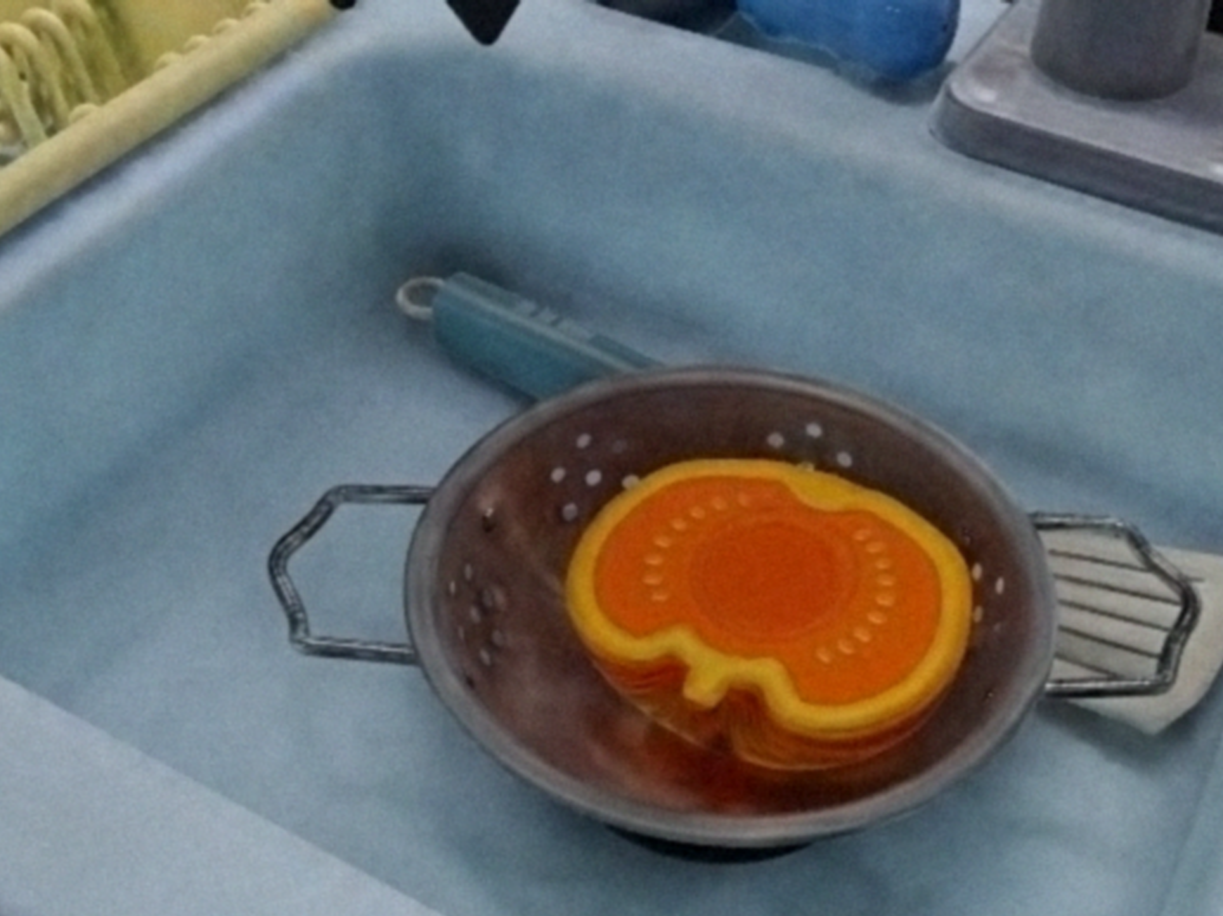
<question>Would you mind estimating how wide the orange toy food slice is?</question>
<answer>2.5 inches</answer>
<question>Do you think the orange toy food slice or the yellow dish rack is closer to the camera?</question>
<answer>the orange toy food slice</answer>
